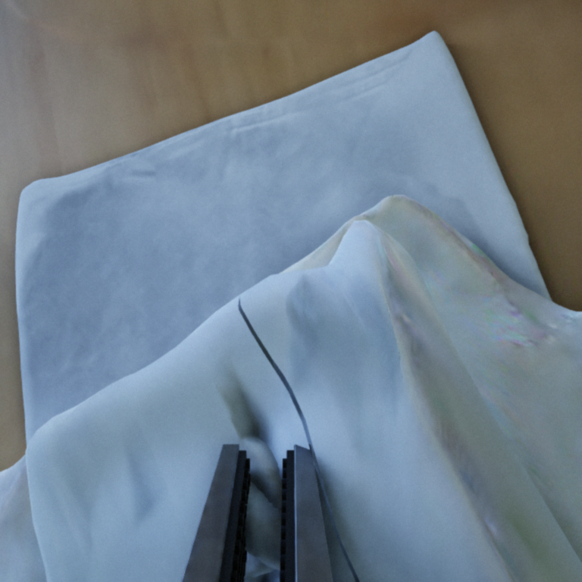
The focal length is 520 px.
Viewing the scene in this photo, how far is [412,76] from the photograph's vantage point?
369mm

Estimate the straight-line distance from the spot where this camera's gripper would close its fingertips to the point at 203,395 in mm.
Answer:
31

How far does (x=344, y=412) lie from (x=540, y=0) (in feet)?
1.228

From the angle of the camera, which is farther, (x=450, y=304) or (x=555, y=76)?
(x=555, y=76)

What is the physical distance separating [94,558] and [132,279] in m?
0.241

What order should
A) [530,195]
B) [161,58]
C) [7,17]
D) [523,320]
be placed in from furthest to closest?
[7,17], [161,58], [530,195], [523,320]

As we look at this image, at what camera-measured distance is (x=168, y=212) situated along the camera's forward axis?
38.7 cm

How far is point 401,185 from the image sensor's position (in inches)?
13.81

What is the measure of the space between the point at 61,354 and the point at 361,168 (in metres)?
0.253

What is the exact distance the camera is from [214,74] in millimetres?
423

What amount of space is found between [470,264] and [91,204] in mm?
285

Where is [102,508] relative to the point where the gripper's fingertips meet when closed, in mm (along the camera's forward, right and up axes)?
(26, -53, -17)

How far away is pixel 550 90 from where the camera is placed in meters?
0.355

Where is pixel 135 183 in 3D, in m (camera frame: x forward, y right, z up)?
(0.400, -0.120, 0.083)

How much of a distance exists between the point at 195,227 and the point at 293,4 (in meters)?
0.205

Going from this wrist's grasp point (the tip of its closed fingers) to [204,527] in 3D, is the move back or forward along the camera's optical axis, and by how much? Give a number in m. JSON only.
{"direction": "back", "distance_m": 0.029}

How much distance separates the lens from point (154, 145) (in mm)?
406

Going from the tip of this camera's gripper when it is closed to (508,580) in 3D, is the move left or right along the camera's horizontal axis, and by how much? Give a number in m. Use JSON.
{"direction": "right", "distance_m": 0.054}

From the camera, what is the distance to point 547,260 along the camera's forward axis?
328 millimetres

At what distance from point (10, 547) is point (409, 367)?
0.849ft

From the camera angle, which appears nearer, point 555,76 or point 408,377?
point 408,377

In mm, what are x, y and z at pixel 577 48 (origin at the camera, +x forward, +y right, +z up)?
(358, 197, 167)

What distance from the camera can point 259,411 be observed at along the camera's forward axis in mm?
148

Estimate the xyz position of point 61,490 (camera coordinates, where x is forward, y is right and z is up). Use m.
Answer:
(0.175, -0.078, -0.067)

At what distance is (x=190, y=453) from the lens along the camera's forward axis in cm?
15.3

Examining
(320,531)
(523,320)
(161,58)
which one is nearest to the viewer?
(320,531)
